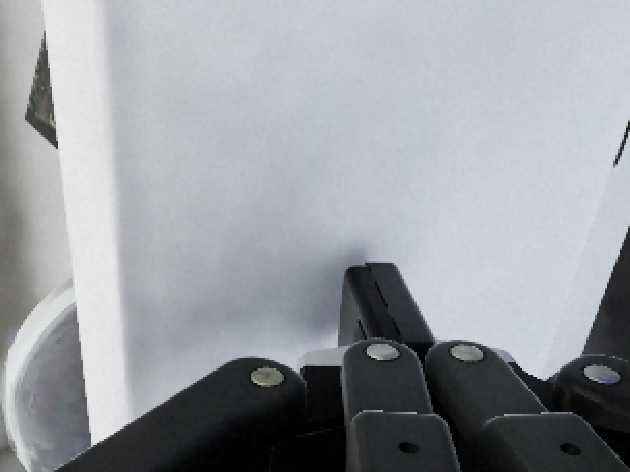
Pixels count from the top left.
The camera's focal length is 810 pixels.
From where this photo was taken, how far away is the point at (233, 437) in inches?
4.3 inches
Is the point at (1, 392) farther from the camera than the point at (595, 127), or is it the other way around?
the point at (1, 392)
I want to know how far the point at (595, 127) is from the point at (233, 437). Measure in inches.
5.7 inches
